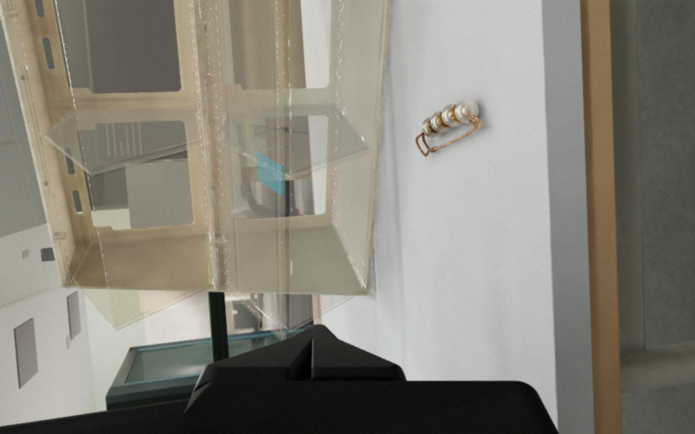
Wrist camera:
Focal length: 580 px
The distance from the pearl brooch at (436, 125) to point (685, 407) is 1021 mm.
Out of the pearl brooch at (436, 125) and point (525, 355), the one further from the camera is the pearl brooch at (436, 125).
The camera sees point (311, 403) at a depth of 113 mm.
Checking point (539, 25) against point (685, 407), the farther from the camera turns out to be point (685, 407).
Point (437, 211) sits 334 mm from the camera.
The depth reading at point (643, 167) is 1111 mm.
